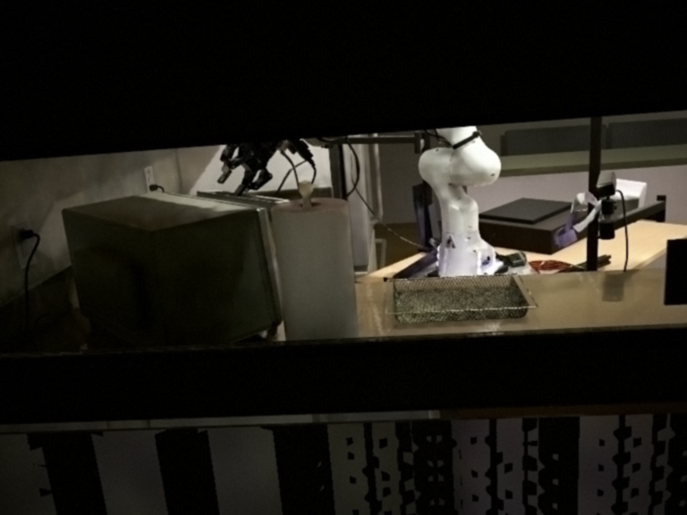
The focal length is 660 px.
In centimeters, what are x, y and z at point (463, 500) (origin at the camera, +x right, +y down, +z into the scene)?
(20.5, 41.4, 112.3)

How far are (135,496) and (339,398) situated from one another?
0.423 meters

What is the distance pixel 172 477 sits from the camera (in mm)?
1142

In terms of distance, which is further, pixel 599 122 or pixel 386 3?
pixel 599 122

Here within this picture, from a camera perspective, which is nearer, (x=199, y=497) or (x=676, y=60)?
(x=676, y=60)

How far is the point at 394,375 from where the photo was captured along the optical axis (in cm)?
105.7

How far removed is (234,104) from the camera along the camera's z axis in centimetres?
95.4

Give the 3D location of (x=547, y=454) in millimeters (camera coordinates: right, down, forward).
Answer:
(335, 323, 1079)

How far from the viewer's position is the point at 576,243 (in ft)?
8.008

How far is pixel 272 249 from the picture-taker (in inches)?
52.24

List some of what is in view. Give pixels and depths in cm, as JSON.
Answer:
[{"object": "frying basket", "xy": [395, 305], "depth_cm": 146.9}, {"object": "white paper towel roll", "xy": [327, 256], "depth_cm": 110.0}, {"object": "closed laptop", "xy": [541, 212], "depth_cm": 247.6}]

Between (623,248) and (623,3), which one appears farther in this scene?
(623,248)

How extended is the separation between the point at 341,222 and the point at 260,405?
33.1 centimetres

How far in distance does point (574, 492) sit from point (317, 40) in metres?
0.830

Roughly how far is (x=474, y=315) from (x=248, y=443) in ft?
1.843

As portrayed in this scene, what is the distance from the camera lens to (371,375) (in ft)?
3.476

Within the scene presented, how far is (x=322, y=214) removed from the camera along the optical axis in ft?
3.544

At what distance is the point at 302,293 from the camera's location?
3.656 feet
